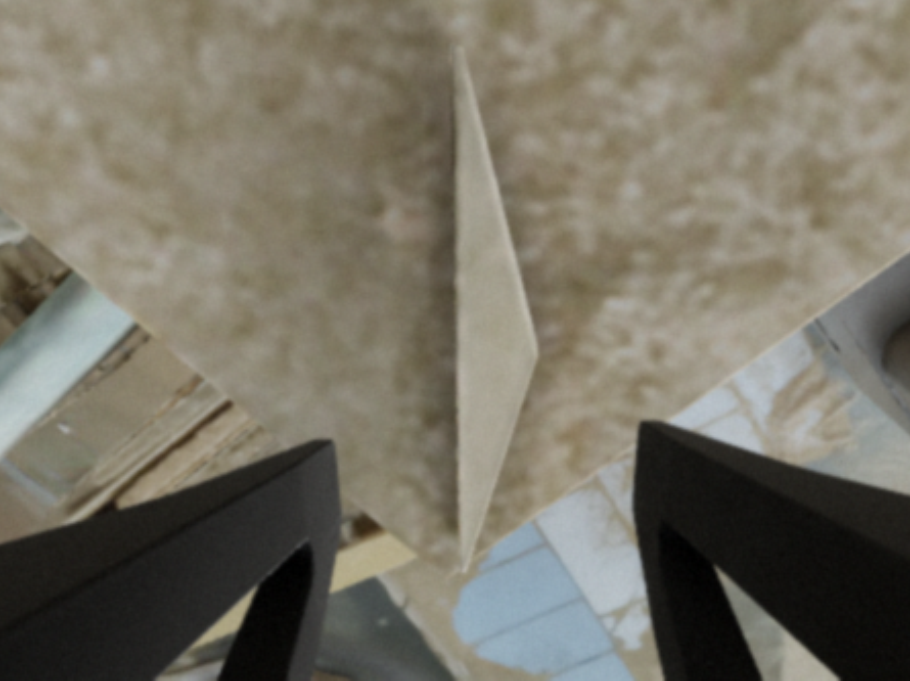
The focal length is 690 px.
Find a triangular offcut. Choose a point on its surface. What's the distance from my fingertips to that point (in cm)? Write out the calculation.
Where the fingertips would meet: at (485, 471), depth: about 9.6 cm
Triangular offcut: at (504, 328), depth: about 11.8 cm
Forward = object depth - fingertip depth = 11.8 - 9.6 = 2.2 cm
Right of the fingertips: about 0.3 cm
Down from the fingertips: about -1.9 cm
Straight-line distance = sqrt(forward^2 + right^2 + down^2) = sqrt(2.2^2 + 0.3^2 + (-1.9)^2) = 2.9 cm
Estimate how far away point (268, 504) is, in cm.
6.8
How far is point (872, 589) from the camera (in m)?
0.04
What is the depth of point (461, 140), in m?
0.11
